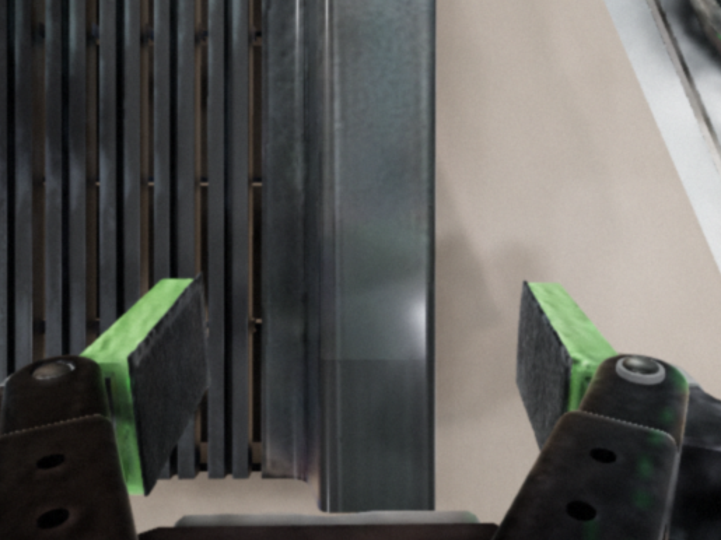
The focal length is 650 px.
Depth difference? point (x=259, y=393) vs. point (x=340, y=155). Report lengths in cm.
5.6 cm

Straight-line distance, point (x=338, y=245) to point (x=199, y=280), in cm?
4.5 cm

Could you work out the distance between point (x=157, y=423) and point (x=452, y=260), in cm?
12.9 cm

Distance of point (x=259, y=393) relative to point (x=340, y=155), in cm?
9.4 cm

